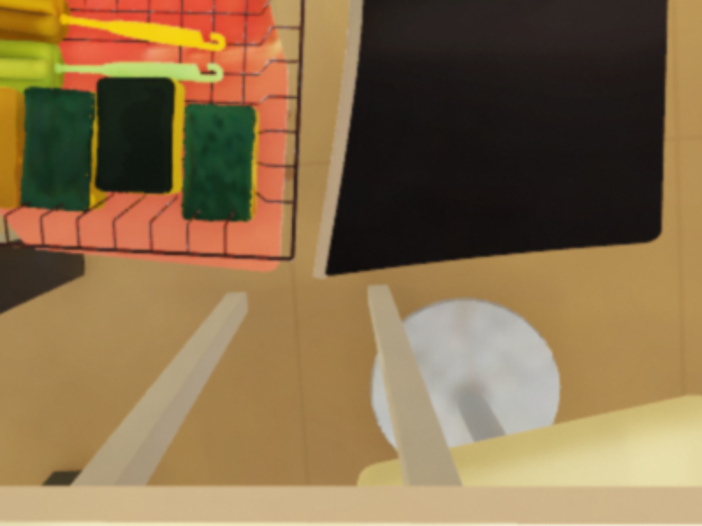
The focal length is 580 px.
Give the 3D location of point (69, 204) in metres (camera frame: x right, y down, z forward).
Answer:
(-0.259, -0.053, 0.511)

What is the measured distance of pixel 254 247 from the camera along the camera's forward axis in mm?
566

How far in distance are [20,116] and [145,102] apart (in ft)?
0.397

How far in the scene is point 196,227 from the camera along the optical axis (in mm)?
559

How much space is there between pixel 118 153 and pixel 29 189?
0.090 meters

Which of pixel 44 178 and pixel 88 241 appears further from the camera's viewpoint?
pixel 88 241

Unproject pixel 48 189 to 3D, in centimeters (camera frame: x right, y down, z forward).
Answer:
(-27.7, -6.8, 50.6)

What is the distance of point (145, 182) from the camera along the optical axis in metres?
0.512

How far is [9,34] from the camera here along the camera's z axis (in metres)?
0.490

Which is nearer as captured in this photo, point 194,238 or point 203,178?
point 203,178

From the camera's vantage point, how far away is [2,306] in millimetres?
933

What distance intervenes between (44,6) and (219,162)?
0.679 feet

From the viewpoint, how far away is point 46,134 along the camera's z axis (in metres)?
0.497

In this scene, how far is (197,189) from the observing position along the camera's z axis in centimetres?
51.4

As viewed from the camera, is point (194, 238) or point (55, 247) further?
point (194, 238)

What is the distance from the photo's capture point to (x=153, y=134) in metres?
0.504

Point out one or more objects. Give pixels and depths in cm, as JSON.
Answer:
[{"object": "green brush", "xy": [11, 67], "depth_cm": 47.6}, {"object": "orange-yellow brush", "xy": [48, 7], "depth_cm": 47.4}]

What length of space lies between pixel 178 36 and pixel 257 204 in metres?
0.174
